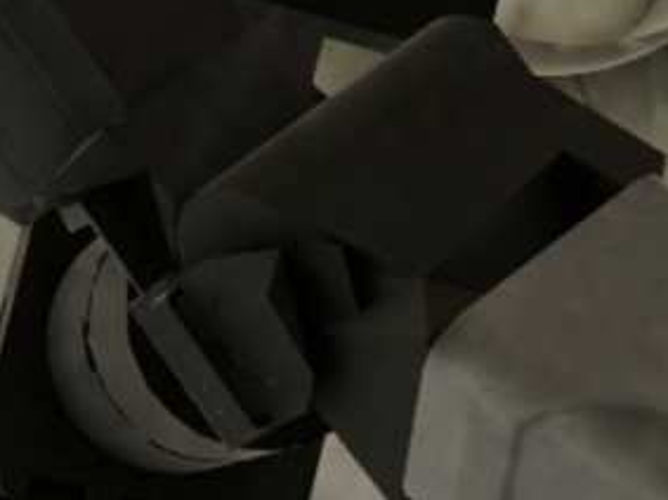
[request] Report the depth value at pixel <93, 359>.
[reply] 1.28 meters.
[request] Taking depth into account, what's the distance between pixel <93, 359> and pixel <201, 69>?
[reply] 0.09 meters.
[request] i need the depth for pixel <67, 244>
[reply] 1.33 meters.
